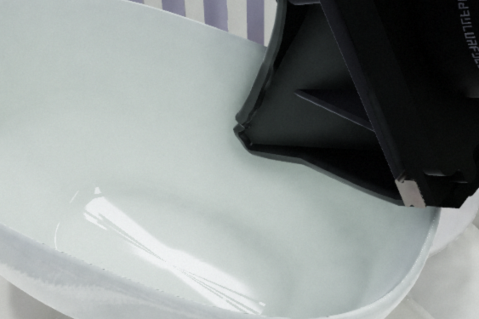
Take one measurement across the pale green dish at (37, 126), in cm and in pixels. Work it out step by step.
Actual size: about 9.5 cm
Opposite edges: (53, 308), (171, 12)
Size in pixels = sqrt((171 - 53)^2 + (308 - 12)^2) = 319 px
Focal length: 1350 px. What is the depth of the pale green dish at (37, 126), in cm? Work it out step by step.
Depth = focal length * actual size / size in pixels = 1350 * 9.5 / 319 = 40.2 cm
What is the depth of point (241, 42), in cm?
40.2
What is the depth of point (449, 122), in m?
0.34
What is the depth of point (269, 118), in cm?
40.8
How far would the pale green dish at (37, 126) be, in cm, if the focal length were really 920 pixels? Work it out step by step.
Depth = focal length * actual size / size in pixels = 920 * 9.5 / 319 = 27.4 cm
